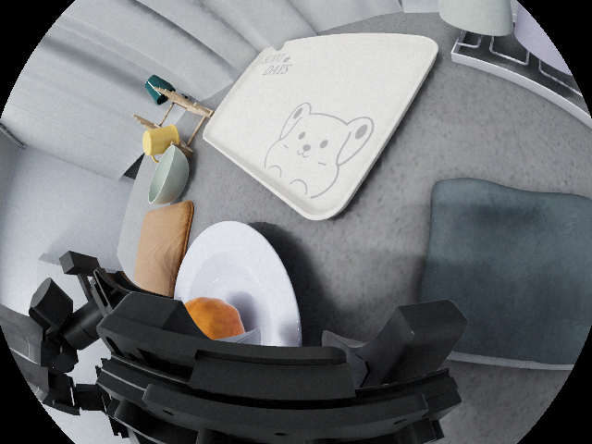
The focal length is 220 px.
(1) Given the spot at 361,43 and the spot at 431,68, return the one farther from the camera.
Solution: the spot at 361,43
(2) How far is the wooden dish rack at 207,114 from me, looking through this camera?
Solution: 42.3 cm
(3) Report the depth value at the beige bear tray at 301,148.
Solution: 23.3 cm
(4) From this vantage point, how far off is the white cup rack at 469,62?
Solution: 12.9 cm
